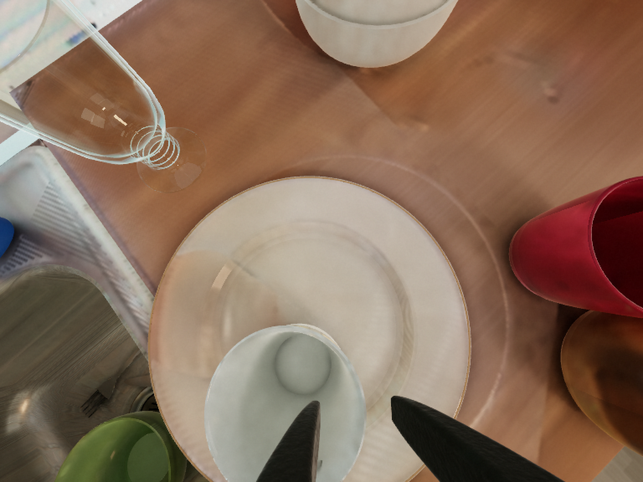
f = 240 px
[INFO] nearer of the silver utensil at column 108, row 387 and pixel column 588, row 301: pixel column 588, row 301
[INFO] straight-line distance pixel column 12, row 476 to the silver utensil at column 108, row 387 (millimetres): 143
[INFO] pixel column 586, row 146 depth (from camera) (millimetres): 235
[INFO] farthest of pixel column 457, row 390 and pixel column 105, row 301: pixel column 105, row 301
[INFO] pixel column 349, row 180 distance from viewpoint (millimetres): 240
